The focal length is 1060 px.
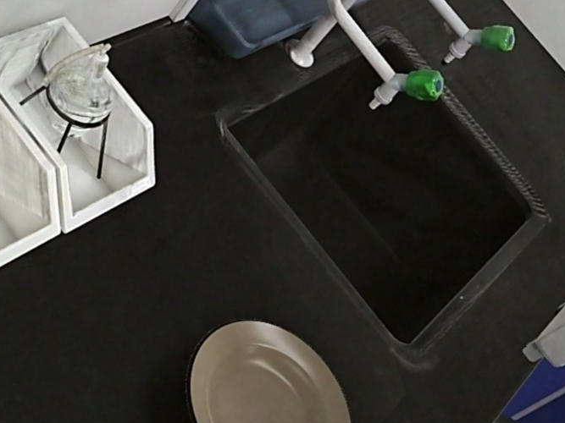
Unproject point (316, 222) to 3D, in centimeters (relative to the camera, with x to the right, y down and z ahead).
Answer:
(6.5, 2.2, 203.2)

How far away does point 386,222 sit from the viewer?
82.00 inches

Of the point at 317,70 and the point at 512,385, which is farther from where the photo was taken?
the point at 317,70

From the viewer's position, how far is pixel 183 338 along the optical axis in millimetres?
1284

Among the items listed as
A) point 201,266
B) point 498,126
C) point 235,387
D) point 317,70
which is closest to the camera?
point 235,387

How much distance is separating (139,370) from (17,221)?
0.220m

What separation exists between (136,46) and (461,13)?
32.80 inches

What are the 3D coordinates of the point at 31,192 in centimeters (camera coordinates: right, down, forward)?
(-27.8, -2.1, 117.6)

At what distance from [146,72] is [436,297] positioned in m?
0.767

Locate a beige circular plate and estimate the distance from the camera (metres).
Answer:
[273,387], 1.285 metres

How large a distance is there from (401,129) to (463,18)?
11.35 inches

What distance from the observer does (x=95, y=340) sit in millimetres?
1211

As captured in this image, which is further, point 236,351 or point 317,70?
point 317,70

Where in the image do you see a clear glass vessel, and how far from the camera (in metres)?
(69, 90), 1.176 metres

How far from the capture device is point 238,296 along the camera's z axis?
1372 mm

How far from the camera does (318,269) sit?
1.485 meters

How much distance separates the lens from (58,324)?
3.919 feet

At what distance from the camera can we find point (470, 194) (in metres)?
1.967

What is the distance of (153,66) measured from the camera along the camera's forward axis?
1517 mm

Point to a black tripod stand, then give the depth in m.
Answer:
[41,89], 1.230 m
